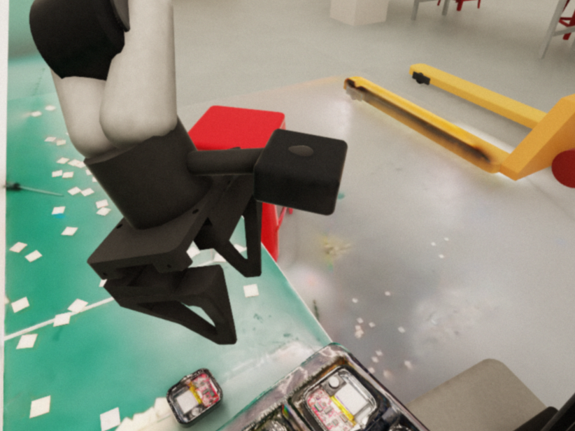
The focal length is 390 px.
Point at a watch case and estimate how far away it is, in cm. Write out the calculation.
Location: (350, 409)
Endpoints: (314, 426), (369, 384)
Size in the image = √((369 - 314)² + (426 - 384)²) = 69 px
True size ≈ 4.5 cm
Depth = focal length · true size / size in the image = 390 · 4.5 / 69 = 25.4 cm
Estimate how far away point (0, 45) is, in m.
1.215
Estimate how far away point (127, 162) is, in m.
0.198
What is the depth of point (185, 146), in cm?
21.8
